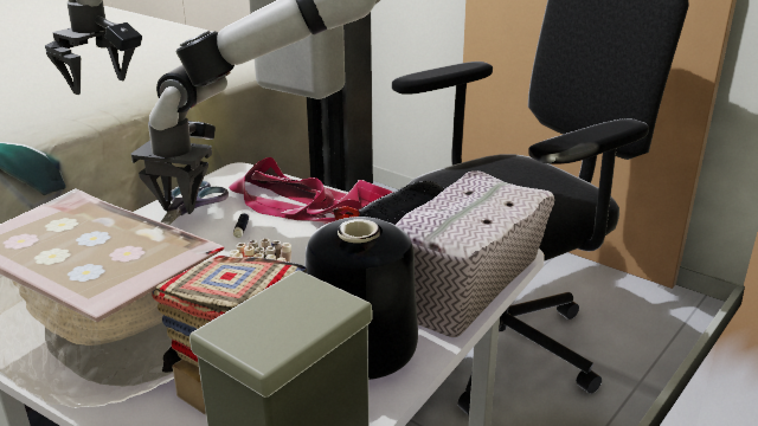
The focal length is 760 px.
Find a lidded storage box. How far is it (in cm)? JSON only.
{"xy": [255, 342], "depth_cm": 63.8}
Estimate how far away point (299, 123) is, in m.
1.919
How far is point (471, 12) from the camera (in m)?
2.416
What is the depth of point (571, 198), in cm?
181.7
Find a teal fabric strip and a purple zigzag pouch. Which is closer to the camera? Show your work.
Teal fabric strip: at (26, 160), depth ~ 137.2 cm
Purple zigzag pouch: at (476, 243), depth ~ 84.5 cm
Depths: 84.5 < 137.2
Answer: purple zigzag pouch
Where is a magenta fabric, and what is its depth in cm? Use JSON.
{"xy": [296, 192], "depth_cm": 125.6}
